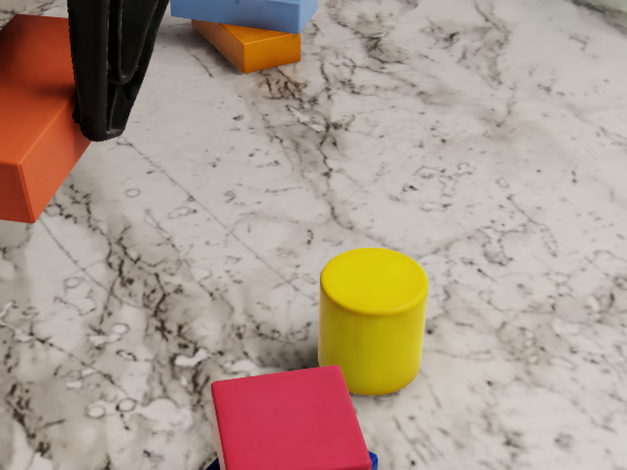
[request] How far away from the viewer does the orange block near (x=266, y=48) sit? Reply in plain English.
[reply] About 44.9 cm.
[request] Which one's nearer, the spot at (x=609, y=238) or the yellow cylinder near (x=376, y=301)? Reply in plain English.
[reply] Closer: the yellow cylinder near (x=376, y=301)
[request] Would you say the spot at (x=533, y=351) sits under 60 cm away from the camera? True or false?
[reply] true
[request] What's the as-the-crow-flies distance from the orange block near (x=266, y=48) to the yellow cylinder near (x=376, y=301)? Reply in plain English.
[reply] Approximately 20.2 cm.
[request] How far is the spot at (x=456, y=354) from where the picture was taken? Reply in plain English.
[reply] Around 30.7 cm.
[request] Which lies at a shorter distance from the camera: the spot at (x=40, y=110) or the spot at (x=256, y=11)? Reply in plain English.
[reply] The nearer one is the spot at (x=40, y=110).
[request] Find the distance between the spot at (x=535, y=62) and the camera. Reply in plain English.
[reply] I'd estimate 46.5 cm.
